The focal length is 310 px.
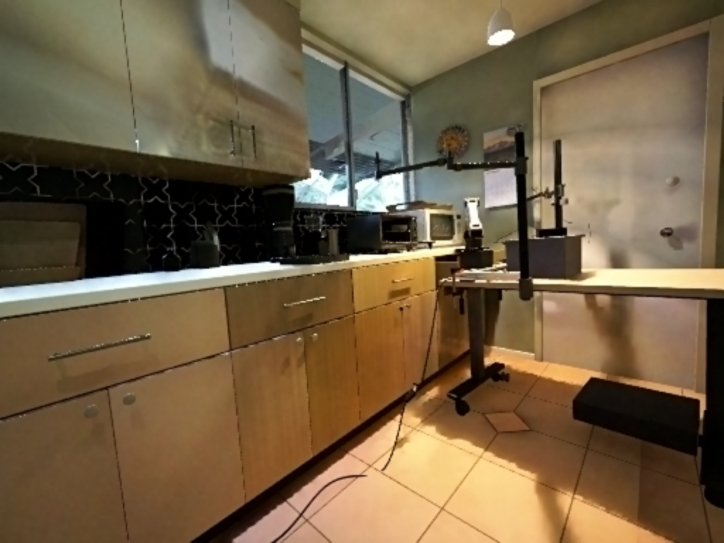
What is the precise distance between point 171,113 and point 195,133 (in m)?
0.095

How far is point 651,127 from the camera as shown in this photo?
1.900 metres

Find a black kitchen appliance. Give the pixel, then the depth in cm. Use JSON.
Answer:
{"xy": [279, 211], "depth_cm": 166.4}

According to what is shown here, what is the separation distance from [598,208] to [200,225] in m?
2.500

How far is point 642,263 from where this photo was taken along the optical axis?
199.5 centimetres

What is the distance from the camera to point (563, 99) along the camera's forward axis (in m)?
2.179

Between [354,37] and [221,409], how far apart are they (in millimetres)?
2449

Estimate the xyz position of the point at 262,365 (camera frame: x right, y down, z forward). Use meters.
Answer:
(-0.363, 0.343, 1.131)

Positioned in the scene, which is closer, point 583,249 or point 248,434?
point 248,434

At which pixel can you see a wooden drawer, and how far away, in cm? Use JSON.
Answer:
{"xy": [371, 292], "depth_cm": 157.3}

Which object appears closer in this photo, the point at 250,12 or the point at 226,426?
the point at 226,426

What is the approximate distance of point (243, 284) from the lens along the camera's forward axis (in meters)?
1.073

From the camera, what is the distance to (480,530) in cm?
107.1

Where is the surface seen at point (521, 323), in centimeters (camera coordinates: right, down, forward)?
(129.2, 41.9, 252.1)

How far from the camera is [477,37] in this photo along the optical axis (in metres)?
2.272

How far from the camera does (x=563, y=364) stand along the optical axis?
2362 millimetres

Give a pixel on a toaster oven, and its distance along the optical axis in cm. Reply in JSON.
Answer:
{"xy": [379, 239], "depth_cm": 196.4}

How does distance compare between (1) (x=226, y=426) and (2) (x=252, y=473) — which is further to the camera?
(2) (x=252, y=473)

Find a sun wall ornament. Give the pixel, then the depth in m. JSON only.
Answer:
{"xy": [453, 137], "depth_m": 2.687}

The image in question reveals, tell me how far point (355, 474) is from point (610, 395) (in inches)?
49.19

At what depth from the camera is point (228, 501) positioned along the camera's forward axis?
1048 mm
